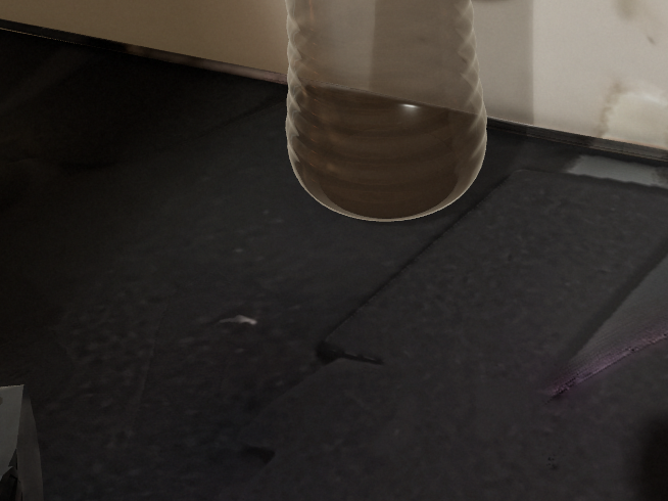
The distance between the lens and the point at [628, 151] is 37 centimeters.
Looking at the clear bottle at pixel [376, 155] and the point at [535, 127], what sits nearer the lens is the clear bottle at pixel [376, 155].
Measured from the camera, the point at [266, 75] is 44 centimeters away.
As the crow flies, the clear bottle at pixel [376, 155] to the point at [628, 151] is 12 centimeters.
